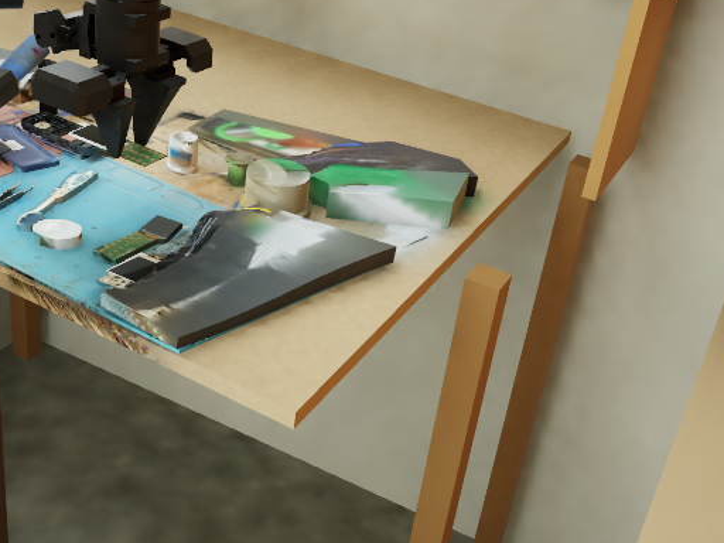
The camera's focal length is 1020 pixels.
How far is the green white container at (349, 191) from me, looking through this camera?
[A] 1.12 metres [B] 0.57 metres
[A]
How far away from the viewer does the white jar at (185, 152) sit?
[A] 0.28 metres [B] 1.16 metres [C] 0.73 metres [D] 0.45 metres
[B]
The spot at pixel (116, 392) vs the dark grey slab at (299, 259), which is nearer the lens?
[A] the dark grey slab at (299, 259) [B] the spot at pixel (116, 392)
[A]
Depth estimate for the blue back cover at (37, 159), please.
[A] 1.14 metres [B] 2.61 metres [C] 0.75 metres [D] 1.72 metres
[A]
